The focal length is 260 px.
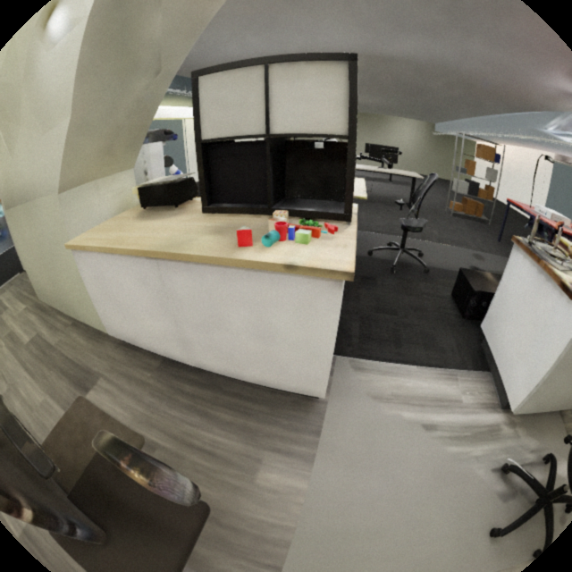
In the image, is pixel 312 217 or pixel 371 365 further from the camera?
pixel 371 365

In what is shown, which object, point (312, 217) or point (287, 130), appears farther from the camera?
point (312, 217)

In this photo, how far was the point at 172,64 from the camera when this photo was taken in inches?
42.00

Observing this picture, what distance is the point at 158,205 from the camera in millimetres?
1470

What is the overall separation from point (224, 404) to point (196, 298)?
2.120 feet

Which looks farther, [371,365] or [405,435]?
[371,365]

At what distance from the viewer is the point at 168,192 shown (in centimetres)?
140.5

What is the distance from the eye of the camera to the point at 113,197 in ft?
4.972

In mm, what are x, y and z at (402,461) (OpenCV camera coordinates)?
(564, 849, 940)

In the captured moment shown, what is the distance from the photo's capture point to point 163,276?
39.92 inches

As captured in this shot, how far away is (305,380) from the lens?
112.6 cm

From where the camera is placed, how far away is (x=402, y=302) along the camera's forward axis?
2.022 metres

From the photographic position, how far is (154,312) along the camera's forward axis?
1.175 meters

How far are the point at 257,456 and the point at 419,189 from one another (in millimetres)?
2560

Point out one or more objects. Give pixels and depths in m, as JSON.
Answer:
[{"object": "office chair", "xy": [412, 228], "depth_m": 2.165}, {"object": "cube shelf cabinet", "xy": [239, 97], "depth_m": 0.908}]

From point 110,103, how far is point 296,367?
174.8 centimetres

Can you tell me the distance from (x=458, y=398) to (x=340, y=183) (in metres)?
1.422

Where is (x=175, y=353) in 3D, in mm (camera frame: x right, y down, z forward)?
(-628, 384, 1326)
